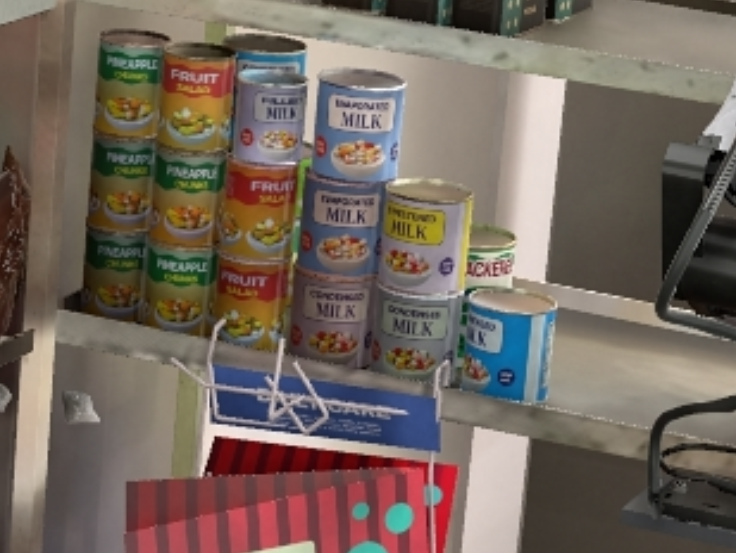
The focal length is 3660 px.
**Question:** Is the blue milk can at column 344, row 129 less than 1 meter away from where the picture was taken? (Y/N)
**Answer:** N.

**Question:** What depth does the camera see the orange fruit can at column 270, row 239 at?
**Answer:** Approx. 3.02 meters.

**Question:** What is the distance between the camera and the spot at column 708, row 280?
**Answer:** Approx. 2.45 meters.

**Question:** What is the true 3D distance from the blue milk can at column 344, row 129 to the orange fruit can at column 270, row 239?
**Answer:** Approx. 0.12 meters.

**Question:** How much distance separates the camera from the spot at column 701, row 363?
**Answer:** Approx. 3.14 meters.

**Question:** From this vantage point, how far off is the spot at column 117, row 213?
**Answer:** Approx. 3.06 meters.

